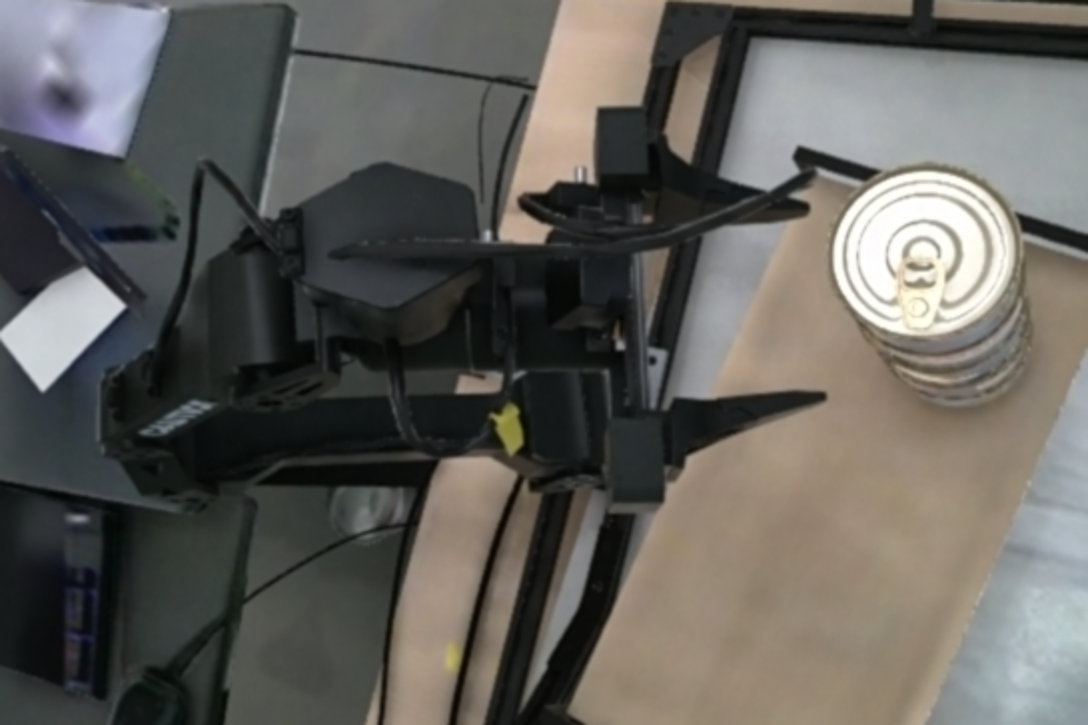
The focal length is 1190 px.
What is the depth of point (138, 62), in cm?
111.7
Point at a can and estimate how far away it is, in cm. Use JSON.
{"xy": [933, 292], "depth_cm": 54.8}
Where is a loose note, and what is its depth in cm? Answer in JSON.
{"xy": [62, 310], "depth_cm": 107.8}
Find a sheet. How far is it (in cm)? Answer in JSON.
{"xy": [90, 92], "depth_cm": 113.5}
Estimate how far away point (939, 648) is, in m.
0.70
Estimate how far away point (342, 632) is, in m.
1.91
